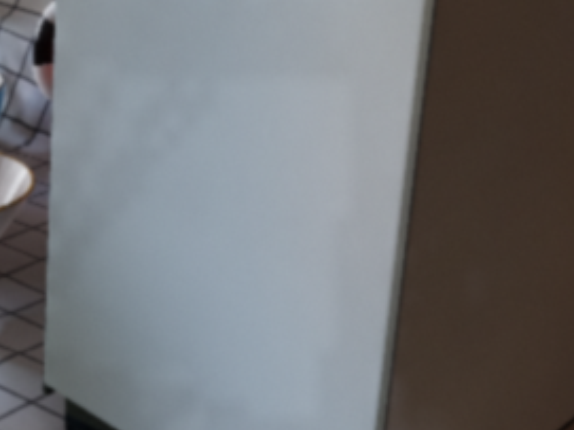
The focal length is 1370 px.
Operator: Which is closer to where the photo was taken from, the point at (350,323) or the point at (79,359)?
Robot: That would be the point at (350,323).
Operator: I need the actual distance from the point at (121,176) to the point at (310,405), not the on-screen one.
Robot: It's about 147 mm.
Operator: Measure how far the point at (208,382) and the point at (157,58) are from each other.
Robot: I'd say 159 mm.
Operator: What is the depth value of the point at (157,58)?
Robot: 643 mm or so.
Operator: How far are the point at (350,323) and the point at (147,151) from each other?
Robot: ~135 mm
